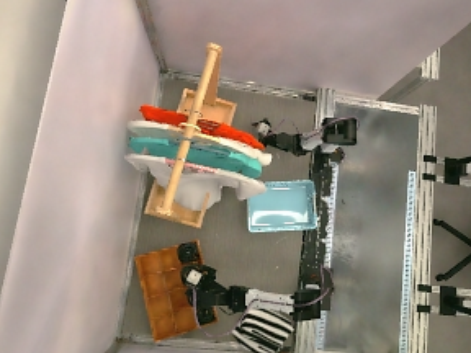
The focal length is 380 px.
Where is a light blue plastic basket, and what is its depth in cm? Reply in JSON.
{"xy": [280, 208], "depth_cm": 169.2}
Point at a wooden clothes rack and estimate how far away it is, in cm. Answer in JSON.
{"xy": [211, 103], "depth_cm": 167.4}
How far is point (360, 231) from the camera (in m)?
1.735
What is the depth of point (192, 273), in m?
1.334
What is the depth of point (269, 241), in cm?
167.0
